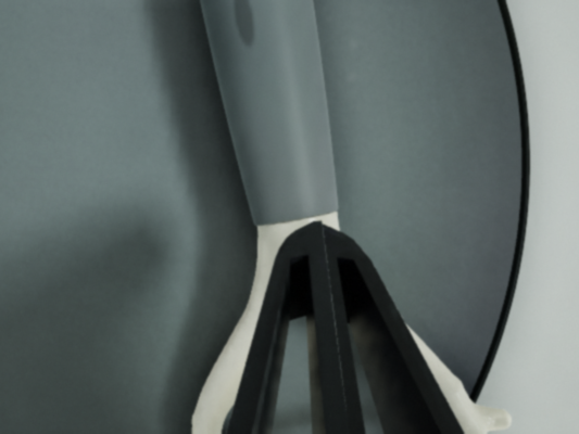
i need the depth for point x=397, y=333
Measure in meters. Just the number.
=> 0.10
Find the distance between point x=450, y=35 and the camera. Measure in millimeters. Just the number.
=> 162
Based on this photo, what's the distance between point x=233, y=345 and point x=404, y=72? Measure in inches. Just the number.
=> 3
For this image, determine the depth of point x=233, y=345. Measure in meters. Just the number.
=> 0.15
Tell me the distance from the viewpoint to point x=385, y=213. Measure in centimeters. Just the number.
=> 17
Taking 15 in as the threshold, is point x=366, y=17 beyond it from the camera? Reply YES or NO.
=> NO
